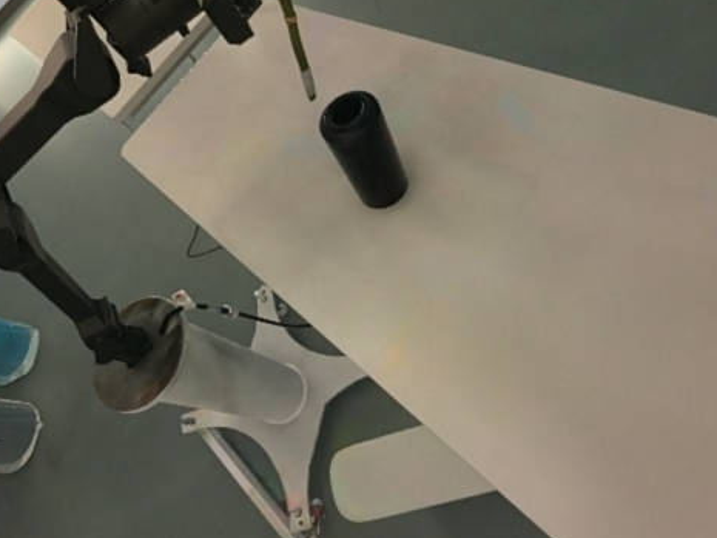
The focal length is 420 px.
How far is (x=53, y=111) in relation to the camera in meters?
0.442

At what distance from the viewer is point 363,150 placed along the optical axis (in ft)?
2.013

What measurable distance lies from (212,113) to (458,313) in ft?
2.612

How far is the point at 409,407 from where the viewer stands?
1.992 ft

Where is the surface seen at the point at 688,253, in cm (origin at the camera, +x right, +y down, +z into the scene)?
(42.0, -1.9, 57.8)

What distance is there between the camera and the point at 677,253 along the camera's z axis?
22.89 inches

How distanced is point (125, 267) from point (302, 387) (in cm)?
128.0

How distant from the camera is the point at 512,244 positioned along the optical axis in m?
0.656

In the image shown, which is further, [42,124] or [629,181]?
[629,181]

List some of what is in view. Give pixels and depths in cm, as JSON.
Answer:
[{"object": "black ribbed vase", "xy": [344, 131], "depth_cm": 59.3}]

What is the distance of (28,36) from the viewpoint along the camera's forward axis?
167.8 cm

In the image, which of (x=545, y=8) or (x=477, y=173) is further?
(x=545, y=8)

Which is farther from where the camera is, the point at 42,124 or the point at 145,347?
the point at 145,347

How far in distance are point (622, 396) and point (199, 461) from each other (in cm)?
142.0

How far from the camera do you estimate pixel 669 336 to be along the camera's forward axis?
54.7 centimetres

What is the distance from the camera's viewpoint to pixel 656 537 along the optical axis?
0.475 metres

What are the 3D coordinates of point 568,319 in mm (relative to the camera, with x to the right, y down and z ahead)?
(278, 69, 590)

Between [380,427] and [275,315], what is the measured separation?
51.5 cm
